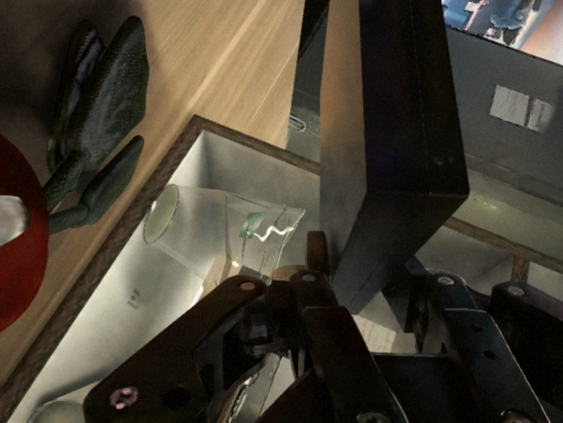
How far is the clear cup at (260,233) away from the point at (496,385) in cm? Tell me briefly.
My estimate is 24 centimeters.

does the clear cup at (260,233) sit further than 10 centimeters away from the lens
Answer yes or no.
yes

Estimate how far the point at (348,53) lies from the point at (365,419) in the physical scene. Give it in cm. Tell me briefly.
Around 9 centimeters, point to point.

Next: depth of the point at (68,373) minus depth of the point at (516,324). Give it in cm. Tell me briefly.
Around 19 centimeters deeper.

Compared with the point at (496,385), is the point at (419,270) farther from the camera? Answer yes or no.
yes

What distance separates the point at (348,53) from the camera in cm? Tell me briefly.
Close to 12 centimeters.

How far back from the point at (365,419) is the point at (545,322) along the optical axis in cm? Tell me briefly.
Around 4 centimeters deeper.

